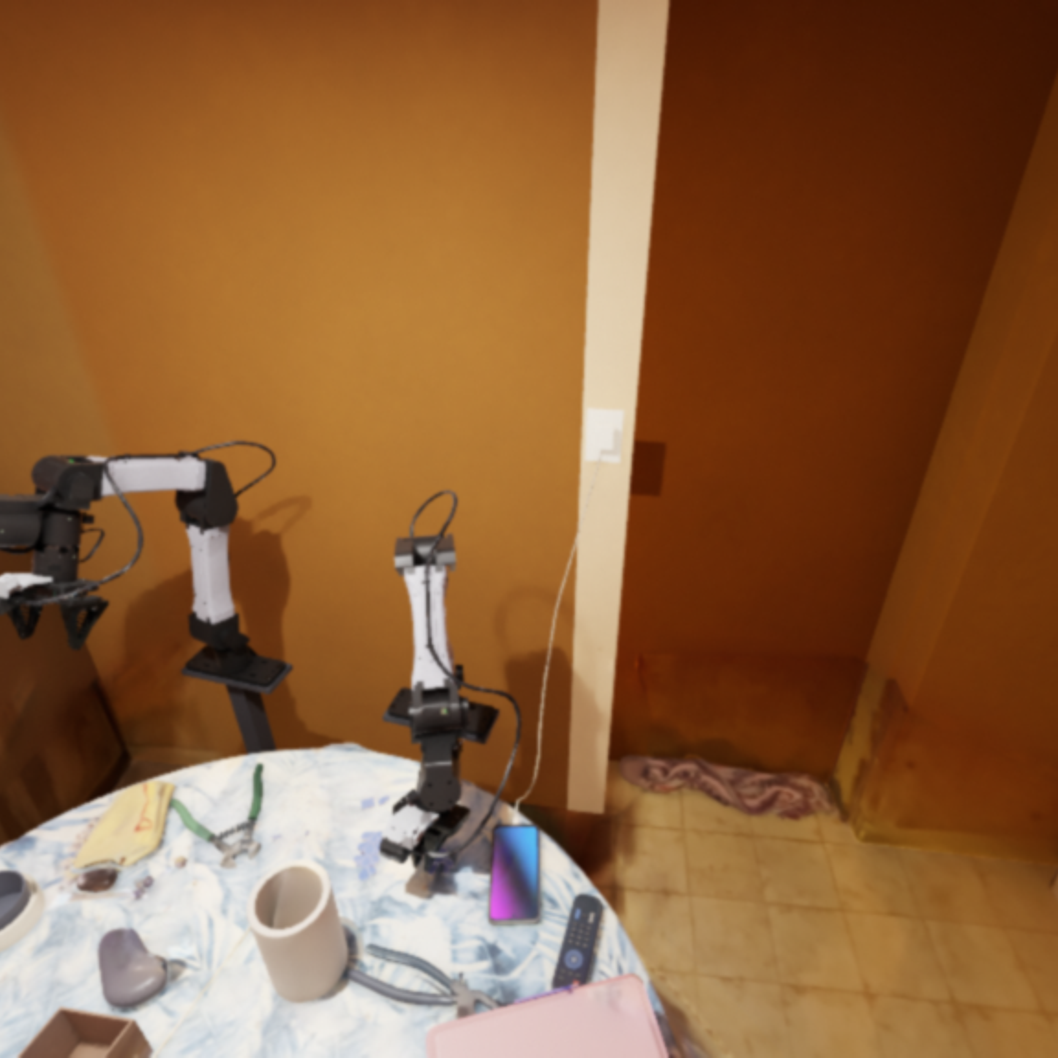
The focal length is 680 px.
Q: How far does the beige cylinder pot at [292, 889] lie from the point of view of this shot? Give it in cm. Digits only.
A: 92.1
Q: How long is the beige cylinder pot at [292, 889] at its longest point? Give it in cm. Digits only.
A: 18.3
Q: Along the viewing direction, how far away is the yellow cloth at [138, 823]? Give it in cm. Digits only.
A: 107.7
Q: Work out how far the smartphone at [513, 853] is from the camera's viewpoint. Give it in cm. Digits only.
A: 107.9
